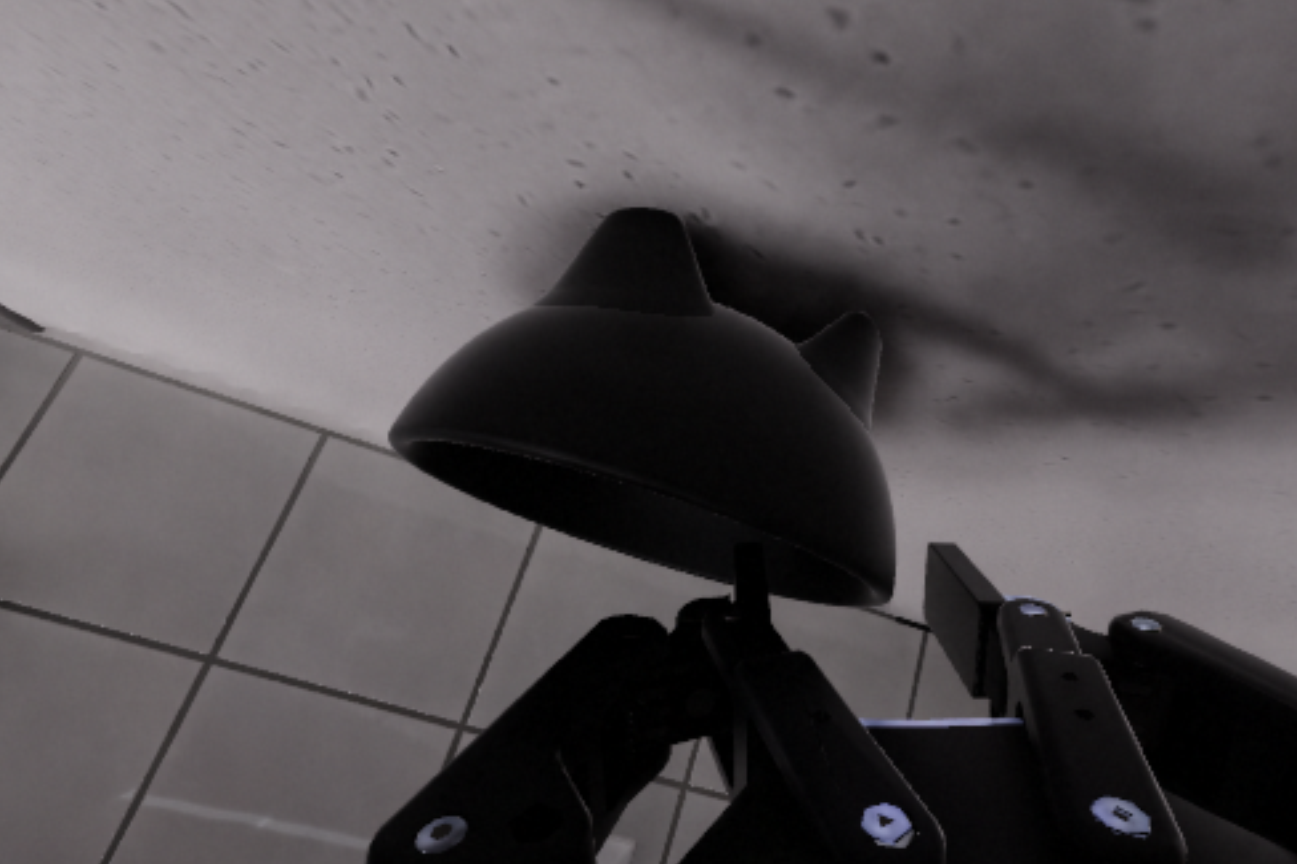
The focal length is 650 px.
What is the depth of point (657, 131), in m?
0.118
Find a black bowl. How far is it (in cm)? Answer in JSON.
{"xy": [657, 463], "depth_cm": 10.5}
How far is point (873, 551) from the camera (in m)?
0.126
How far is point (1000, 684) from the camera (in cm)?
12.6
